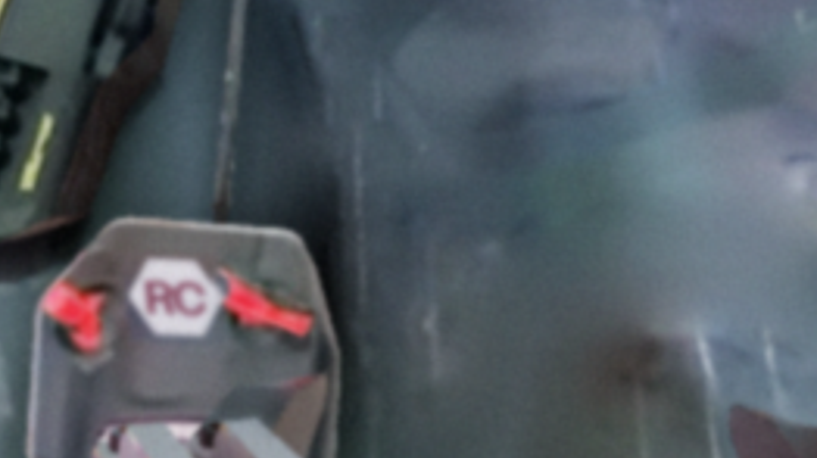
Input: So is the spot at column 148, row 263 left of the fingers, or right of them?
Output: left
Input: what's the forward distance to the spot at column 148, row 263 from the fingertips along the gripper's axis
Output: ~0.056 m
